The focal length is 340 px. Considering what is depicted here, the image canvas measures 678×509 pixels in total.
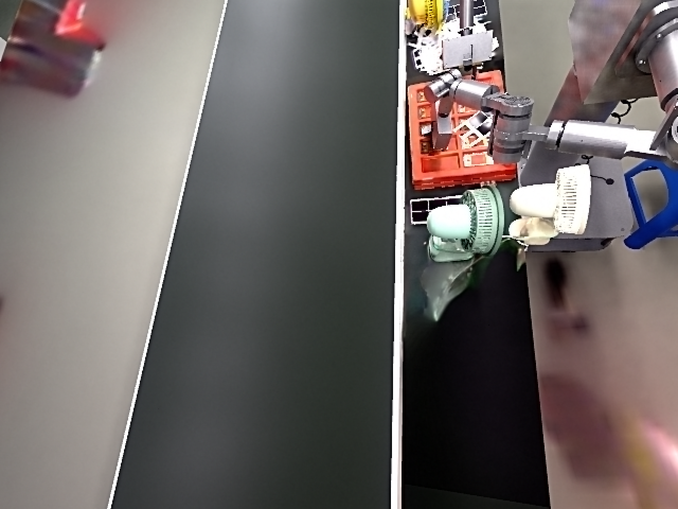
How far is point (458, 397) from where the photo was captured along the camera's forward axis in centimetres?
99.2

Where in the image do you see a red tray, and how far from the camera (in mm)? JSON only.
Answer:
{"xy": [425, 169], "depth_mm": 1200}

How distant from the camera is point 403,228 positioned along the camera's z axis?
1197 mm

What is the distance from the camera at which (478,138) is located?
3.885 feet

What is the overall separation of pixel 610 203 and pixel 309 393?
1.44 metres

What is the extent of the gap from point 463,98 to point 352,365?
27.40 inches

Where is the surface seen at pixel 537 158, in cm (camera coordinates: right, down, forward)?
(73.8, -35.6, 124.8)

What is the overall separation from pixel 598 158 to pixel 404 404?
130.5cm

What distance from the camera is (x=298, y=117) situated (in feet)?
2.74

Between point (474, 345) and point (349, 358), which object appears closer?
point (349, 358)

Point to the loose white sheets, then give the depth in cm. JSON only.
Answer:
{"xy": [432, 63], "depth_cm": 137.2}

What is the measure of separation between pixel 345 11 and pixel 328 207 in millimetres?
581

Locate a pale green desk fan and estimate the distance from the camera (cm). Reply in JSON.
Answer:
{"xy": [474, 222], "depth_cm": 88.7}

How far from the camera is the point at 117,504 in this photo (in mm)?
649

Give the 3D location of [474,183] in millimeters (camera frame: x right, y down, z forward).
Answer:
(475, -248, 1181)

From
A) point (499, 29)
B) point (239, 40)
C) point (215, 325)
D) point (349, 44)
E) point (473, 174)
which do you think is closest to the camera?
point (215, 325)

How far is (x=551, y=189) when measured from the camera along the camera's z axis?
36.40 inches

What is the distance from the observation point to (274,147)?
82.3 centimetres

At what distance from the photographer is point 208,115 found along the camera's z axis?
0.92 metres

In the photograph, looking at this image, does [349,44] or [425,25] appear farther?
[425,25]
